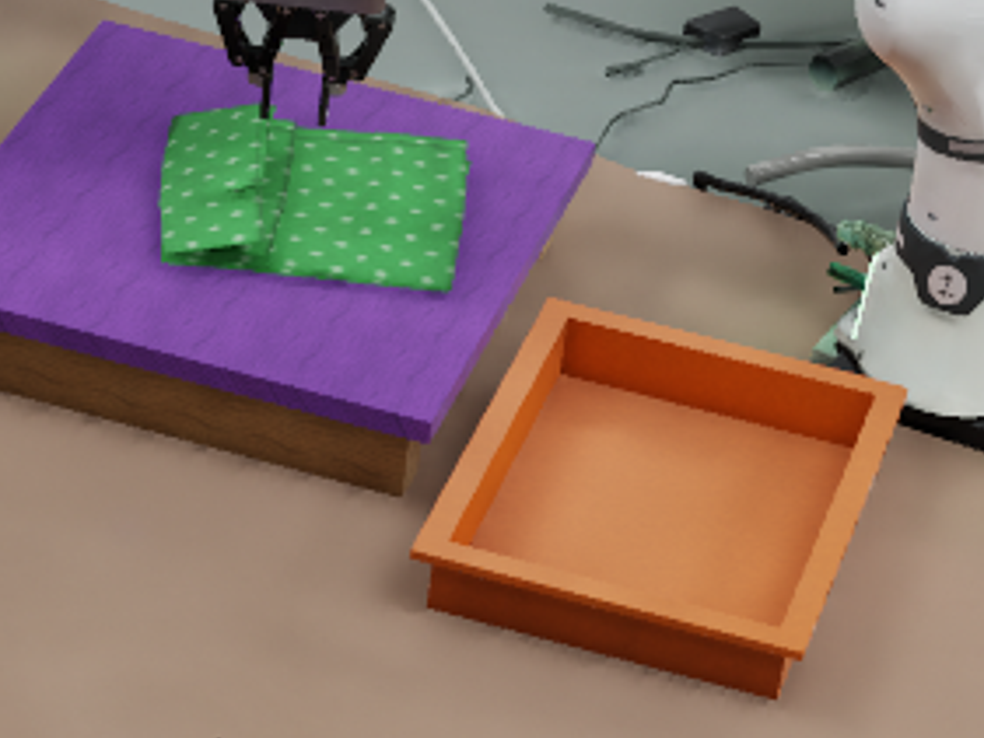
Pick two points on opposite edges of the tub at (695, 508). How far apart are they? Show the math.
Real span ≈ 29.5 cm
Opposite edges: (465, 444), (846, 545)
Span in the image = √((846 − 465)² + (545 − 444)²) = 394 px
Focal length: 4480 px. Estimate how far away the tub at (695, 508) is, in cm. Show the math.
Depth = focal length × real span / span in the image = 4480 × 29.5 / 394 = 335.4 cm
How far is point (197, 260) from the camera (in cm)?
346.5
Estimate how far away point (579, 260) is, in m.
3.71
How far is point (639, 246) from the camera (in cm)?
373.7
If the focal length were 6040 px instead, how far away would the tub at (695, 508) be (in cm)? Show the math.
Depth = focal length × real span / span in the image = 6040 × 29.5 / 394 = 452.2 cm
